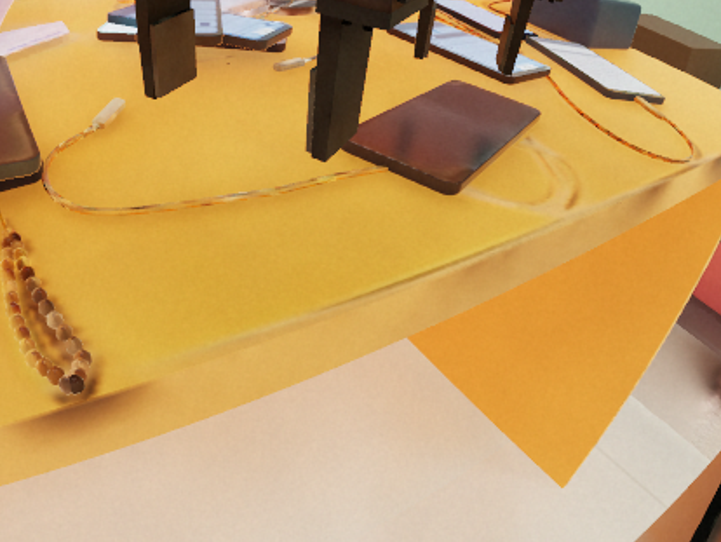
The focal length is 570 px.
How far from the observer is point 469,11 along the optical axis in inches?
26.52

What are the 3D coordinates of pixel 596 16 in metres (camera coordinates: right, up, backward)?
(0.300, 0.316, -0.624)

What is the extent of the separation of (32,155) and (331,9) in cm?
16.6

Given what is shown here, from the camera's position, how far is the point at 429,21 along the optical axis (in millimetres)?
352

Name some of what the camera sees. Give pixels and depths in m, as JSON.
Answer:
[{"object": "dark phone", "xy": [481, 122], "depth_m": 0.366}, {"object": "lit phone", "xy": [232, 32], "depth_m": 0.424}, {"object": "beaded strap", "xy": [77, 351], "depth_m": 0.177}]

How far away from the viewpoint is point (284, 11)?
0.55 metres

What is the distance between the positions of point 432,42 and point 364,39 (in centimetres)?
35.2

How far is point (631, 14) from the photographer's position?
66.0cm

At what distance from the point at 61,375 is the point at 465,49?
18.61 inches

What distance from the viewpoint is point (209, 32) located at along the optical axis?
392 mm

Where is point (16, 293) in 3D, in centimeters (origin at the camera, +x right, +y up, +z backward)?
(-12.9, -1.2, -18.8)

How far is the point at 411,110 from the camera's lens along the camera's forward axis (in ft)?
1.20

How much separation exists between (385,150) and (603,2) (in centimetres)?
49.9

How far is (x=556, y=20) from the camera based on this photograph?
2.209 feet

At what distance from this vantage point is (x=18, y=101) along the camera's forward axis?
0.28 metres
